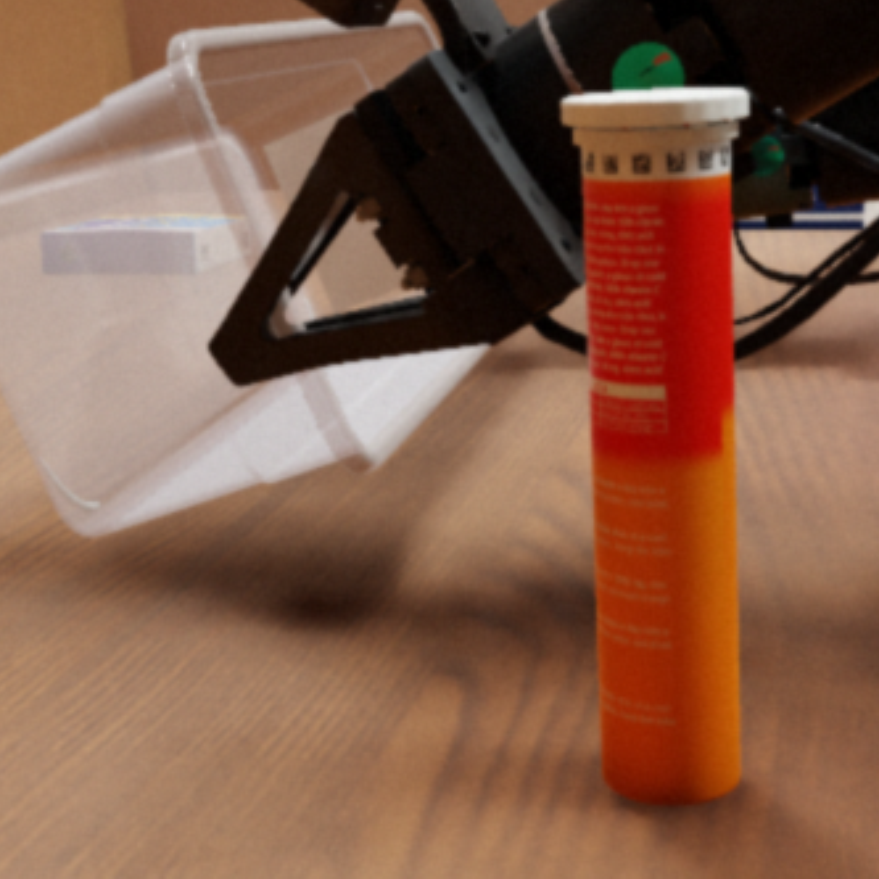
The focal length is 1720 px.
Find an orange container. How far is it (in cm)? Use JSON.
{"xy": [679, 418], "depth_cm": 31.7}
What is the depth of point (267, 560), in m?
0.498
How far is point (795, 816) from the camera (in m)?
0.326
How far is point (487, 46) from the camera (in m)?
0.420
